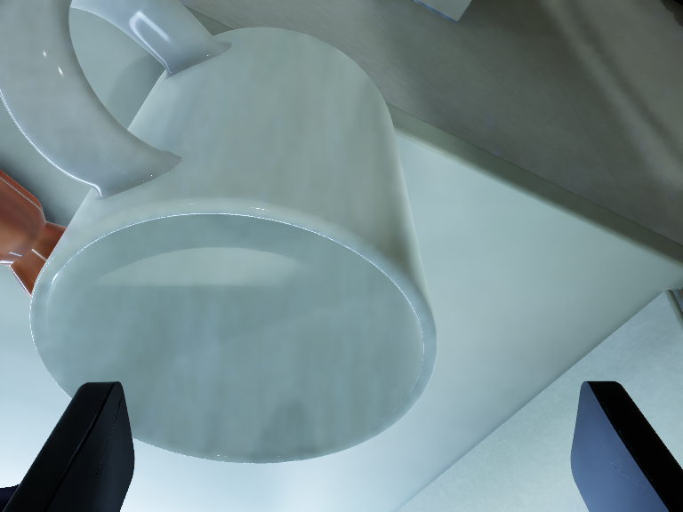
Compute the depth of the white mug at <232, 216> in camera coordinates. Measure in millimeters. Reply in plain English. From the viewpoint of this photo, the white mug at <232, 216> is 243 millimeters away.
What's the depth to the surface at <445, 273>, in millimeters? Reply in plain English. The surface at <445, 273> appears at a camera distance of 278 millimeters.
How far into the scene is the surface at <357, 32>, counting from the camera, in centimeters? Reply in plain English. The surface at <357, 32> lies at roughly 30.4 centimeters from the camera.
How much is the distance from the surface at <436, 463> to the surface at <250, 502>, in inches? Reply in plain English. A straight line from the surface at <436, 463> to the surface at <250, 502> would be 4.7 inches long.
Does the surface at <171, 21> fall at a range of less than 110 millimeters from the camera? No
